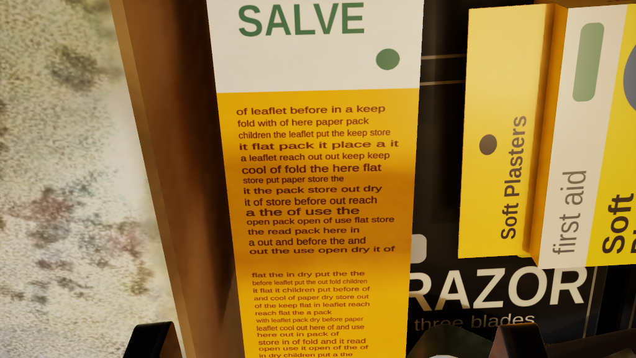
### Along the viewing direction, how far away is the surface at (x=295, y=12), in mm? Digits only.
123

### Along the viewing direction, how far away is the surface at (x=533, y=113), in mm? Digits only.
159

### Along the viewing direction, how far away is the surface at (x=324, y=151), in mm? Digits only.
137

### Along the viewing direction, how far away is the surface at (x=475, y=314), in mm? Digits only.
211

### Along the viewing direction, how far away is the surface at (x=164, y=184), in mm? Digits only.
153

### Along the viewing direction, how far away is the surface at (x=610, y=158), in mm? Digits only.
156

